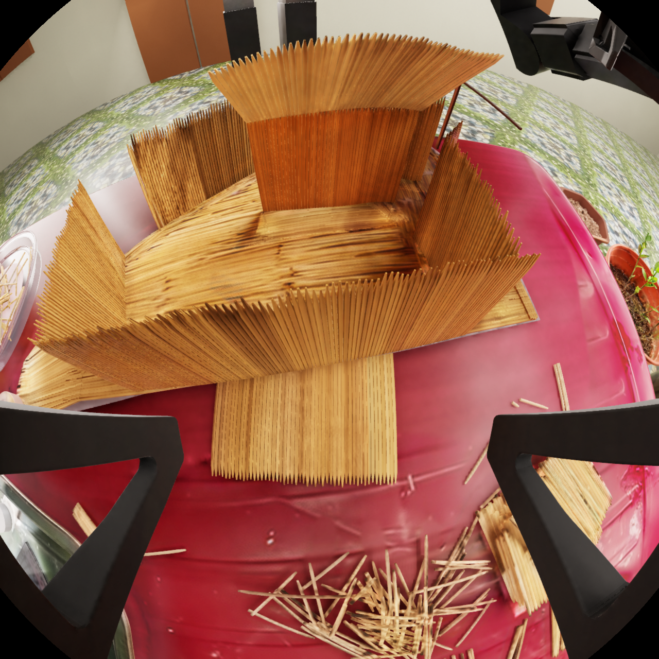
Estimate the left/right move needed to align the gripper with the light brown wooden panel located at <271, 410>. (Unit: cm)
2.6 centimetres left
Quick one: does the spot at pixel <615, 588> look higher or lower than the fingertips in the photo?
lower
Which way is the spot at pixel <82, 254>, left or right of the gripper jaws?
left
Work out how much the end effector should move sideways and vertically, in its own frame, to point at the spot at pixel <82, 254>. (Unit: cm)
11.2 centimetres left, 6.3 centimetres up
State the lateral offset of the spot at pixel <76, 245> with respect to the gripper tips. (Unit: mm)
111 millimetres left
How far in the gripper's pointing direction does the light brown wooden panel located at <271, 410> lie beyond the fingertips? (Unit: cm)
4.3 centimetres
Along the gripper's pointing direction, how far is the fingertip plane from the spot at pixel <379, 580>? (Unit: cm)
0.6 centimetres
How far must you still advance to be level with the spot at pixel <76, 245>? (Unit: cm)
2.1 centimetres
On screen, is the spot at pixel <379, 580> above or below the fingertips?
below
